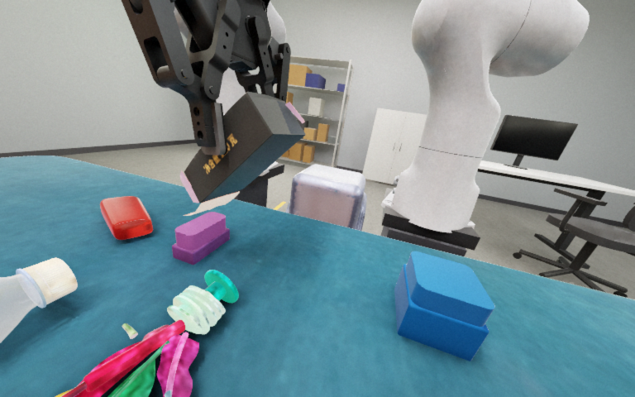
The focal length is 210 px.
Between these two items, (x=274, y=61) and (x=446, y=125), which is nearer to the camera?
(x=274, y=61)

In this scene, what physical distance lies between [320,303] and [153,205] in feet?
1.113

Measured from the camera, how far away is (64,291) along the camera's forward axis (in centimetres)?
16.7

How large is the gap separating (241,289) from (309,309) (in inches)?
3.04

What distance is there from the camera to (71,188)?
0.380 meters

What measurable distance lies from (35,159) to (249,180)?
645 mm

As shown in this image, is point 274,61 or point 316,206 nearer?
point 274,61

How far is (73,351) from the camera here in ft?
0.499

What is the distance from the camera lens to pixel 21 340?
6.06 inches

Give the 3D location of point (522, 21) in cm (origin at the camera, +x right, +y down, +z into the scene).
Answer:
(28.1, -24.4, 28.5)

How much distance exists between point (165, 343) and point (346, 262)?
0.690 ft

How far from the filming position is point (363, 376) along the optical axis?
16.4 centimetres

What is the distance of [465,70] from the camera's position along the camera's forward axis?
312 mm

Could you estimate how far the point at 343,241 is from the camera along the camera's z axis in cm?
34.4

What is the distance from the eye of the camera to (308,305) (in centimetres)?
21.9

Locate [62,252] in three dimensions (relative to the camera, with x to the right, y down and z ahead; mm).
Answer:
(-291, 62, 237)
